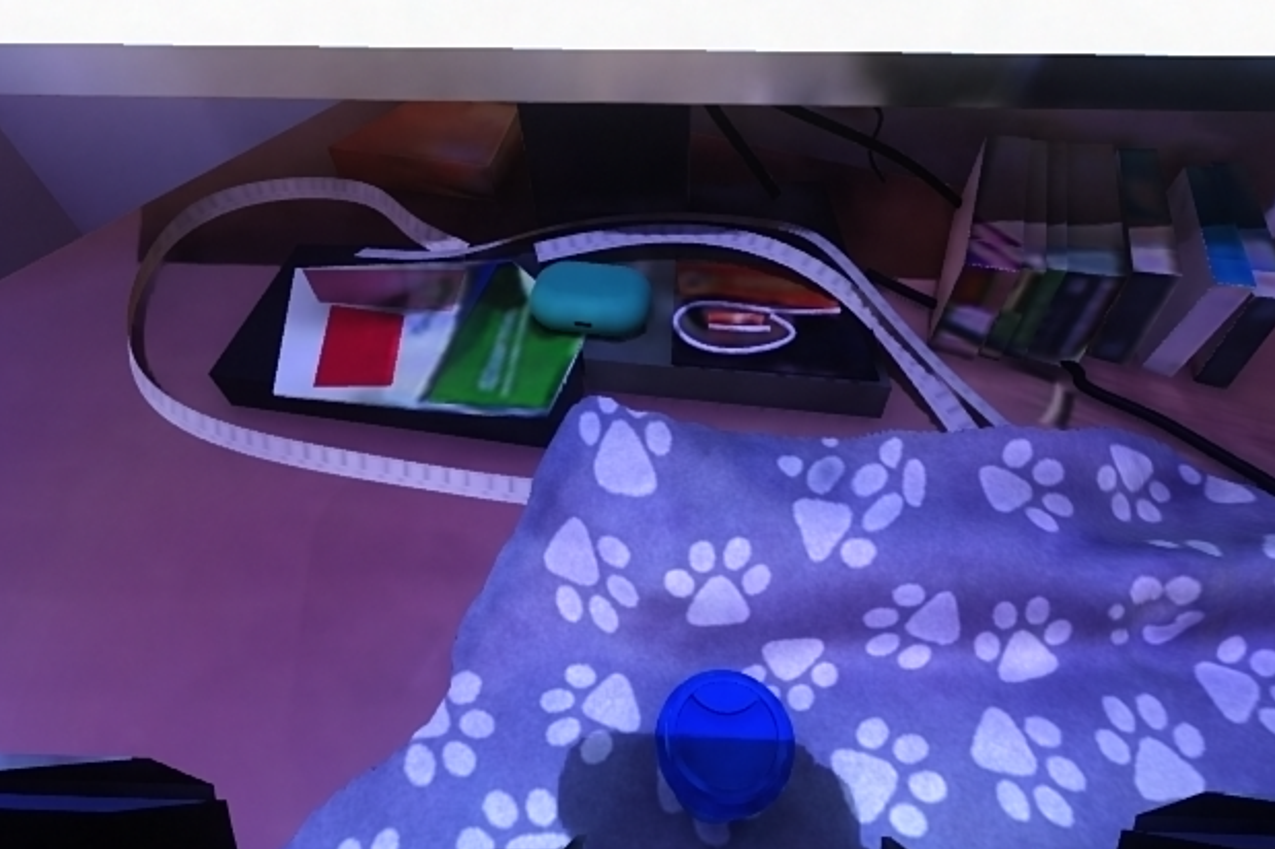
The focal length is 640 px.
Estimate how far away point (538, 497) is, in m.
0.244
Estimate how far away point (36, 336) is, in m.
0.360
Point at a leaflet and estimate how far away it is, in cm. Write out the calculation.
Location: (373, 343)
Edge pixels: (284, 325), (584, 342)
Apparent size = √((584 - 284)² + (342 - 325)²) = 300 px
Real size ≈ 15.6 cm
Depth = focal length · real size / apparent size = 640 · 15.6 / 300 = 33.3 cm
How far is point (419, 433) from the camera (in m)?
0.312
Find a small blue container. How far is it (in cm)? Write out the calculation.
Location: (728, 771)
Edge pixels: (661, 769), (788, 719)
Apparent size = √((788 - 661)² + (769 - 719)²) = 136 px
Real size ≈ 3.8 cm
Depth = focal length · real size / apparent size = 640 · 3.8 / 136 = 17.9 cm
